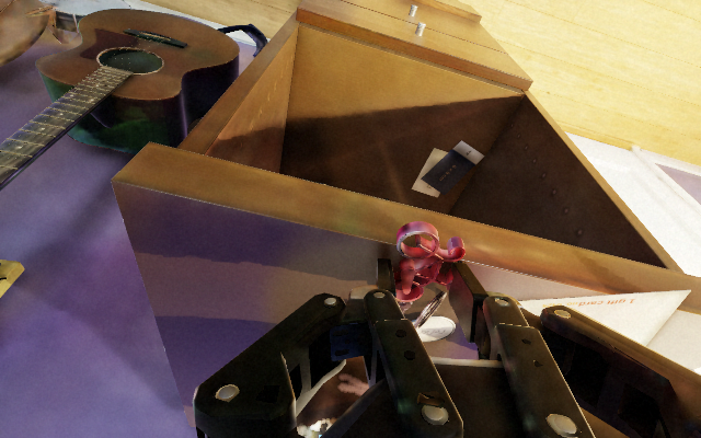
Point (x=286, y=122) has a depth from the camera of 52.7 cm.
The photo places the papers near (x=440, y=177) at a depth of 57.8 cm.
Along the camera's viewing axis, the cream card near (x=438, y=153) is 54.8 cm out.
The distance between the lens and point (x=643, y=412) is 9.6 cm.
